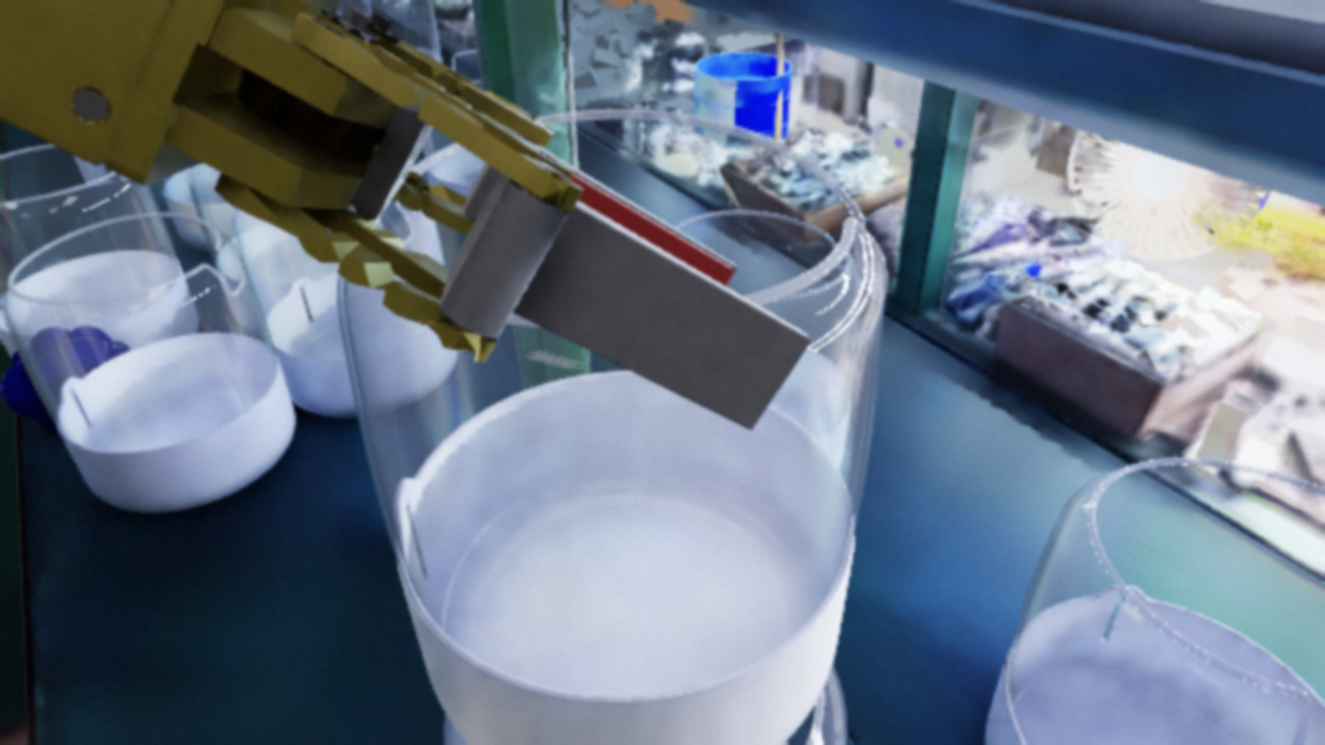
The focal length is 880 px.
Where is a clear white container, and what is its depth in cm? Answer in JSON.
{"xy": [187, 371], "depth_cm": 66.7}
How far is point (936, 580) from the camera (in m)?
0.657
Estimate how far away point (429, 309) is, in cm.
14.4
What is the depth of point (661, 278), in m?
0.167
